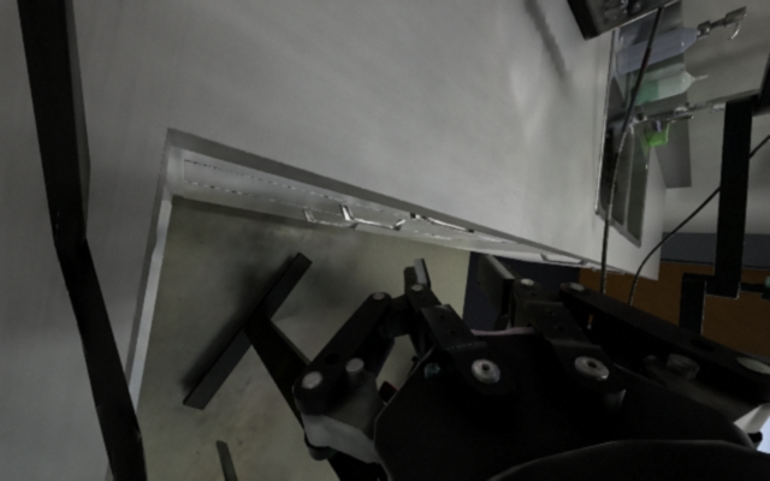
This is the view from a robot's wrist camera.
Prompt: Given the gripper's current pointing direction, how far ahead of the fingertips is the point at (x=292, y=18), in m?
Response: 0.042m

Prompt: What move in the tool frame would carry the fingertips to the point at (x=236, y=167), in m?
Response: left: 0.233m; up: 0.057m; forward: 0.170m

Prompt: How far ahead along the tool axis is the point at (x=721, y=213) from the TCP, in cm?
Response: 18.3cm

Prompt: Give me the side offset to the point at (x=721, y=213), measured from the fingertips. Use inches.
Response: right: 15.4in

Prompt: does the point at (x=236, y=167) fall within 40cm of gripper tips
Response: yes

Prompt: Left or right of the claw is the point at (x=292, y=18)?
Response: left

